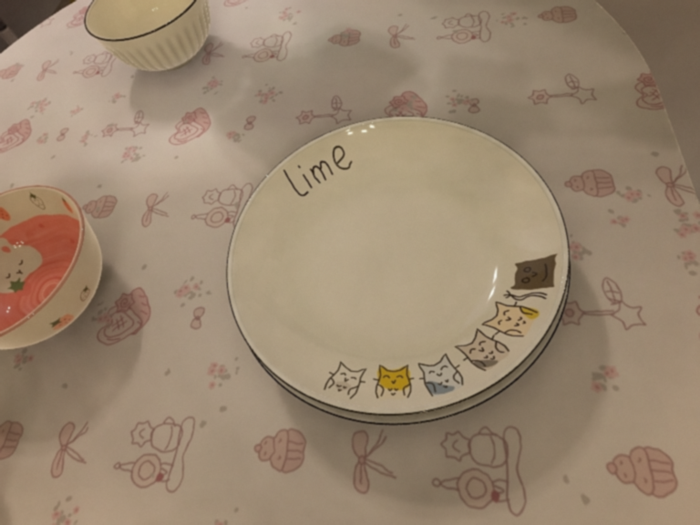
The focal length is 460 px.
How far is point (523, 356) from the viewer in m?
0.233

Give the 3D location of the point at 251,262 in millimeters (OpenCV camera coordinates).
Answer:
(-64, 0, 300)

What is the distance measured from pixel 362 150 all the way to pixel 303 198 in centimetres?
5.4

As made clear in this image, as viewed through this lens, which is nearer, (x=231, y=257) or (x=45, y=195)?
(x=231, y=257)

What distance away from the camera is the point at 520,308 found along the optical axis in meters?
0.259

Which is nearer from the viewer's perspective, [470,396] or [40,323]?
[470,396]

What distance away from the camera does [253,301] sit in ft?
0.936

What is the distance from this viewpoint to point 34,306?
0.352 meters

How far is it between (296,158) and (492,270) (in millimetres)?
153

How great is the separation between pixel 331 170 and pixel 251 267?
9.2 centimetres

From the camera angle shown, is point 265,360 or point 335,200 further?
point 335,200

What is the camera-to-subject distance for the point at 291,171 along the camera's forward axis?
1.068 feet

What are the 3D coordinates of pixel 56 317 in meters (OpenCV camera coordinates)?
(-0.194, 0.036, 0.306)

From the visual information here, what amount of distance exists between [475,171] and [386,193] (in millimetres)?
61

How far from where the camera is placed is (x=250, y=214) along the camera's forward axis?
31.0cm

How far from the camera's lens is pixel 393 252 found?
30.4 cm

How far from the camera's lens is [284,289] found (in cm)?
29.9

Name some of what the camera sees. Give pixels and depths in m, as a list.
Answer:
- white cartoon plate (341,280): 0.301 m
